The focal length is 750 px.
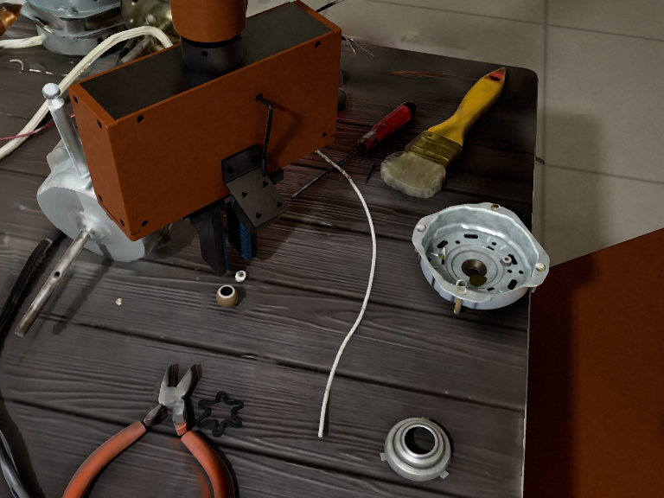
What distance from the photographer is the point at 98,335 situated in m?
0.526

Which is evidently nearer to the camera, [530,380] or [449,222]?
[449,222]

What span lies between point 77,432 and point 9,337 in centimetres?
9.5

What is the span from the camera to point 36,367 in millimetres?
507

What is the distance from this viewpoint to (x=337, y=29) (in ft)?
1.490

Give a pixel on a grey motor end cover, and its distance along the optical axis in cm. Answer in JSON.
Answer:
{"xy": [515, 233], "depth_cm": 58.1}

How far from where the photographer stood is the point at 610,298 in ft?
2.516

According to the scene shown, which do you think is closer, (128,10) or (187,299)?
(187,299)

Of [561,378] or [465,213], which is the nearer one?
[465,213]

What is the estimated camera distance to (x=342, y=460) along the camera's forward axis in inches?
18.49

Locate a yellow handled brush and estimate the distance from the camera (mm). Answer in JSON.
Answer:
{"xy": [409, 177], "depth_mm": 633}

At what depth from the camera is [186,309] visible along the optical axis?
0.545m

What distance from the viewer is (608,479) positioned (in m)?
0.633

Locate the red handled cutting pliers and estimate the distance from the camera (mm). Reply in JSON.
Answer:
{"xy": [177, 394], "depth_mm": 488}

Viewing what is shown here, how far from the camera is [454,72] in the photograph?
761mm

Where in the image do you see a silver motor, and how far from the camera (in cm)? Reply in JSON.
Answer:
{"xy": [83, 216], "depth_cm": 52.3}

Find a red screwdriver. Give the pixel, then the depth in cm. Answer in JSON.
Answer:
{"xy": [386, 128], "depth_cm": 67.6}

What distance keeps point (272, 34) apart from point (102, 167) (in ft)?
0.415

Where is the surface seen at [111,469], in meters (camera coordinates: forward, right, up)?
(0.460, -0.134, -0.134)

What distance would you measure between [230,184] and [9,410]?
20.4 cm

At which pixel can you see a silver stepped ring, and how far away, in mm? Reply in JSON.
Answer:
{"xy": [428, 466], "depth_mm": 460}

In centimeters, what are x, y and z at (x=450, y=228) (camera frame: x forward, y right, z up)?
(59.8, 9.4, 1.6)

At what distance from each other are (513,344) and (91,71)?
1.582ft
